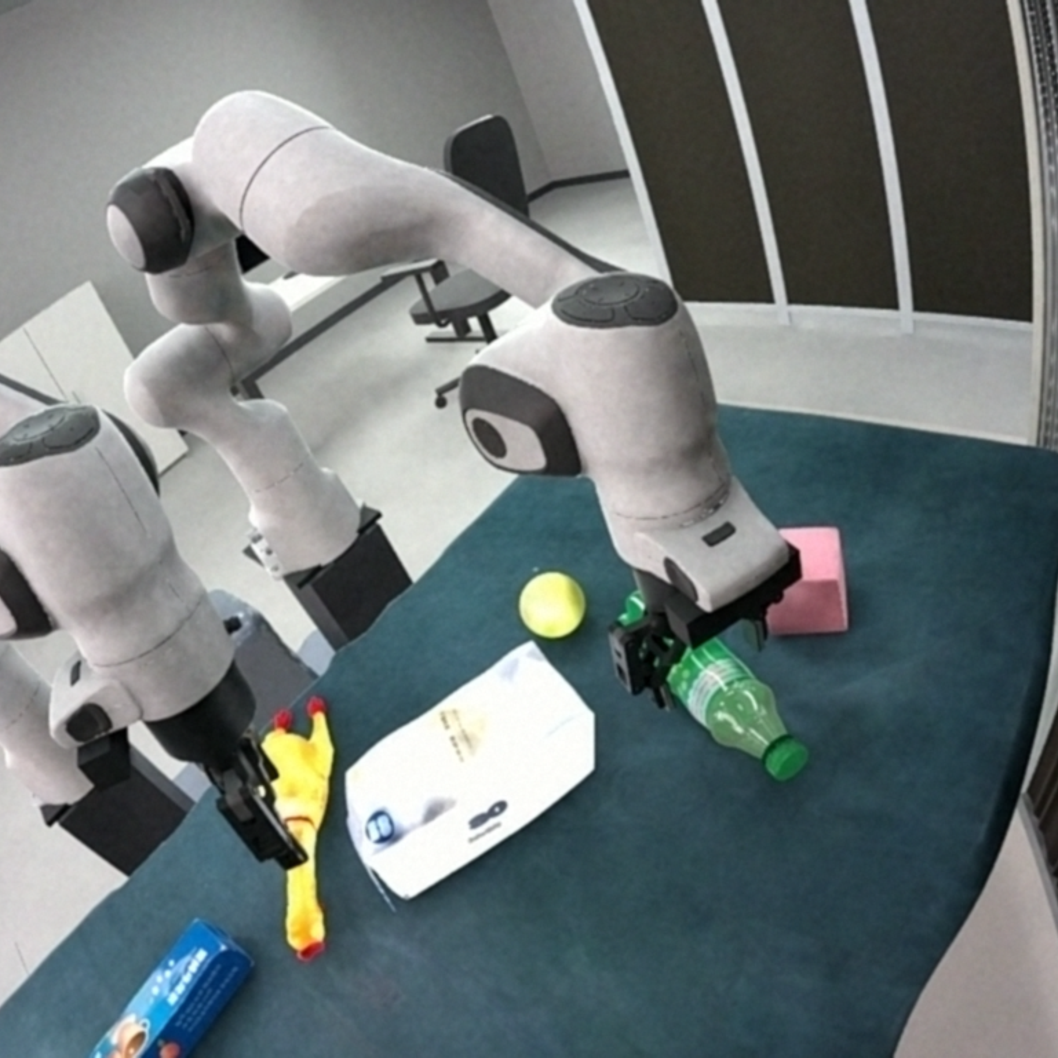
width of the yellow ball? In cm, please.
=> 6.4
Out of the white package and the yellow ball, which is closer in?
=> white package
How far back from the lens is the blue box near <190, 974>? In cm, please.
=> 48.3
